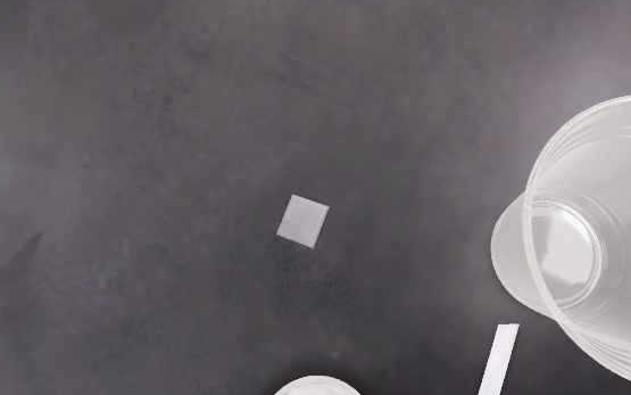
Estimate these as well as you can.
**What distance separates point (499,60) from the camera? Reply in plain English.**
Somewhere near 225mm.

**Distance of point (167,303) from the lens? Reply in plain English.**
Looks like 198mm.

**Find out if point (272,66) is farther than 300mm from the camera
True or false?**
false

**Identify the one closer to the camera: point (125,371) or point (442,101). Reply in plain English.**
That would be point (125,371).

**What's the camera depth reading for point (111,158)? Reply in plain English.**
Point (111,158) sits about 212mm away.

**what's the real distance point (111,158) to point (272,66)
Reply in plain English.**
I'd say 93mm.

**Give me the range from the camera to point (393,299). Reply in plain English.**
Approximately 199mm.

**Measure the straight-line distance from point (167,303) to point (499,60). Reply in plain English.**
The distance is about 208mm.

